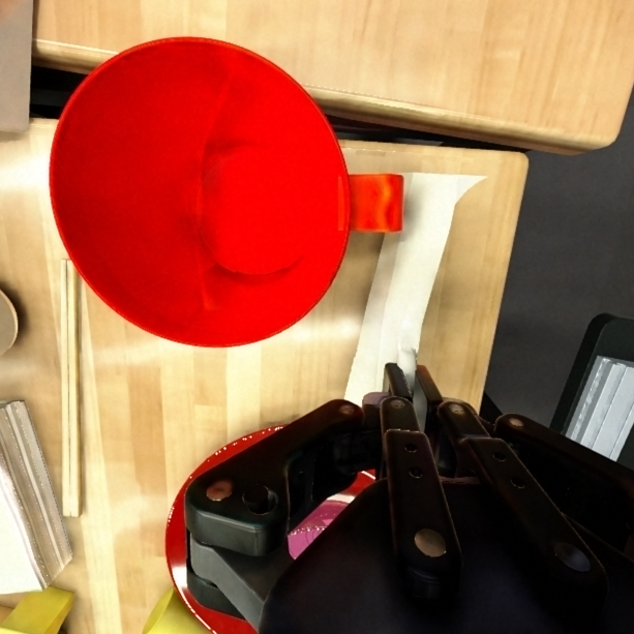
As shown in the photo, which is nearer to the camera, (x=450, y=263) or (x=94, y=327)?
(x=450, y=263)

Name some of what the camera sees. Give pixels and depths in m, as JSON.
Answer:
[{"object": "red container", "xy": [250, 227], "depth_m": 0.237}, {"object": "yellow arch block", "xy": [39, 633], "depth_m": 0.320}, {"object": "yellow cylinder block", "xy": [174, 627], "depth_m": 0.312}]

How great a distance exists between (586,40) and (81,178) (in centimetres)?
29.7

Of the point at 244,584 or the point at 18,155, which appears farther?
the point at 18,155

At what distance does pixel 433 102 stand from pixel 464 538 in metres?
0.23

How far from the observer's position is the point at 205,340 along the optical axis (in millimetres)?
174

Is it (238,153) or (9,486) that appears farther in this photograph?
(9,486)

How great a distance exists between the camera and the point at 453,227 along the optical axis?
0.23m

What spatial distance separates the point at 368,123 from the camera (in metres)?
0.25

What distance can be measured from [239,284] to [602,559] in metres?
0.21

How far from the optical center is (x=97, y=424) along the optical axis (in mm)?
297

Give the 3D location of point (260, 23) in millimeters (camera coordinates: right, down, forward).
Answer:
(-34, -182, 204)

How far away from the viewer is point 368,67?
0.20 metres

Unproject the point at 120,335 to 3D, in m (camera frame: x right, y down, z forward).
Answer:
(-0.149, 0.013, 0.273)

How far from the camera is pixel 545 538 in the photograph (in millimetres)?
63

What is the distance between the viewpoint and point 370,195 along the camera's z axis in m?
0.15

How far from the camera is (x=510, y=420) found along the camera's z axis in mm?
109

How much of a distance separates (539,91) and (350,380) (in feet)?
0.74
